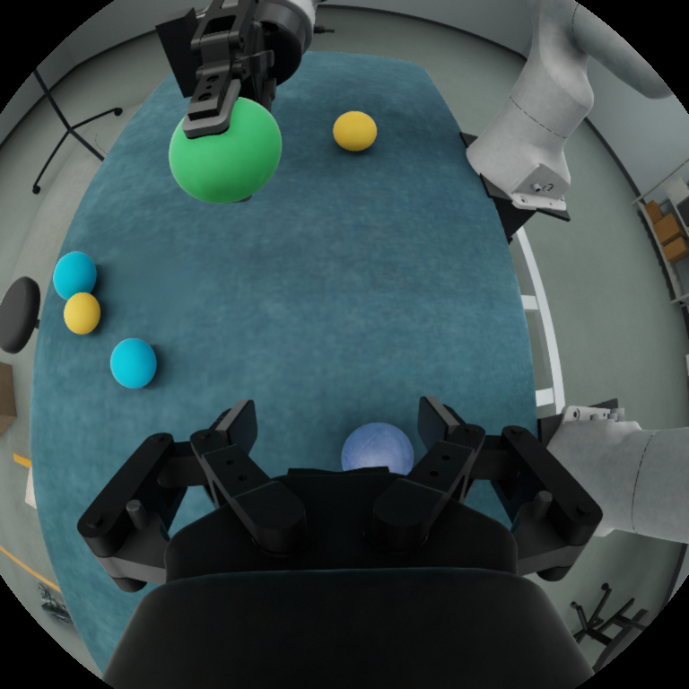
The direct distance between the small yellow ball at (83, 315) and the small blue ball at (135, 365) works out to 11.0 cm.
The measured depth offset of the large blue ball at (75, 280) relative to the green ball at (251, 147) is 11.7 cm.
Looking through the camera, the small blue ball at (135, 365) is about 21.5 cm away.
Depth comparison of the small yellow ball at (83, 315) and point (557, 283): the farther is point (557, 283).
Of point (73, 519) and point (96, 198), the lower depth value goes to point (73, 519).
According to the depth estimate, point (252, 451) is 25.1 cm from the camera.
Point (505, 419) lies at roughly 28.4 cm from the camera.
